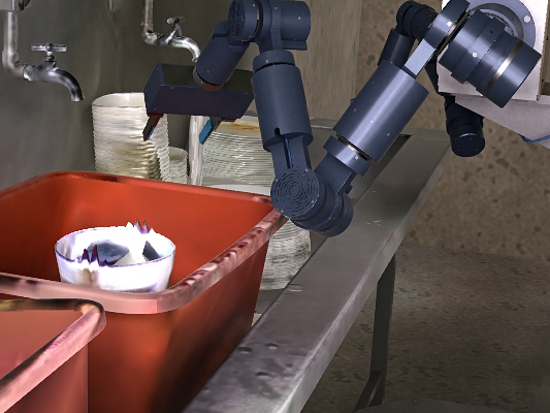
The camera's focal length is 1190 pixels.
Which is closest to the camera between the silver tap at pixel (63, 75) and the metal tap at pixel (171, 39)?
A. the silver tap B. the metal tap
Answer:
A.
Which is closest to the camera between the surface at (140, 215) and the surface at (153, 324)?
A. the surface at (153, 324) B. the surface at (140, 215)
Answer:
A.
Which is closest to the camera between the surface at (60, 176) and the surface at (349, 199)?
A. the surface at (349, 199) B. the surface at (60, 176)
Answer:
A.
